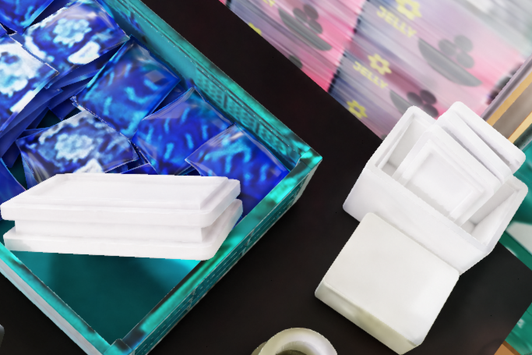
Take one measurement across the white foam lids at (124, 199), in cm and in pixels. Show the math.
Physical span ≈ 27.9 cm
Opposite edges: (16, 196), (231, 202)
Span in the image = sqrt((231 - 16)^2 + (202 - 196)^2) = 215 px
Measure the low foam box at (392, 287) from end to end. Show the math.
Physical span ≈ 17.0 cm
Opposite edges: (340, 252), (436, 317)
Span in the image = sqrt((436 - 340)^2 + (317 - 252)^2) = 116 px
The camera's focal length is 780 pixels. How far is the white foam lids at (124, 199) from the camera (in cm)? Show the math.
Distance from the camera = focal length * physical span / span in the image = 780 * 27.9 / 215 = 101.2 cm
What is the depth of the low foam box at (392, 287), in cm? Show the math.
Distance from the camera = focal length * physical span / span in the image = 780 * 17.0 / 116 = 114.3 cm
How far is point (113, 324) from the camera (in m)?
1.102
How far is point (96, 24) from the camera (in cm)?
116.4
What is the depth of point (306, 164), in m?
1.101
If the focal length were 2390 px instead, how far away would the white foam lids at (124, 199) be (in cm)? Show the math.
Distance from the camera = focal length * physical span / span in the image = 2390 * 27.9 / 215 = 310.1 cm
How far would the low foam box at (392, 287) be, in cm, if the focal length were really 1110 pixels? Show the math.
Distance from the camera = focal length * physical span / span in the image = 1110 * 17.0 / 116 = 162.7 cm
